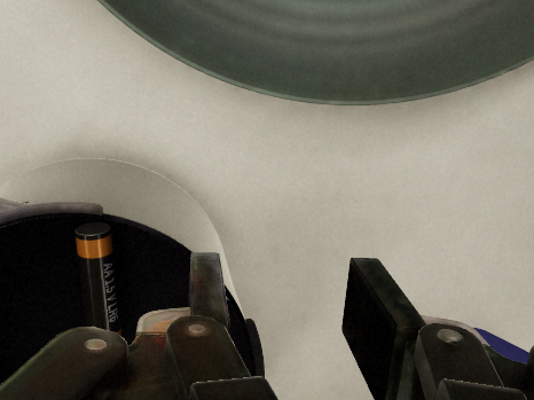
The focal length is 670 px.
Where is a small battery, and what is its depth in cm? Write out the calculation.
Location: (96, 258)
Edges: (81, 281), (115, 278)
Span in pixels = sqrt((115 - 81)^2 + (281 - 278)^2) = 34 px
Physical span ≈ 1.4 cm
Distance from the camera = focal length * physical span / span in pixels = 670 * 1.4 / 34 = 27.6 cm
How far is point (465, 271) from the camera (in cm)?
28.9
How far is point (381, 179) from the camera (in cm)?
27.4
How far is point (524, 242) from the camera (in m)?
0.286
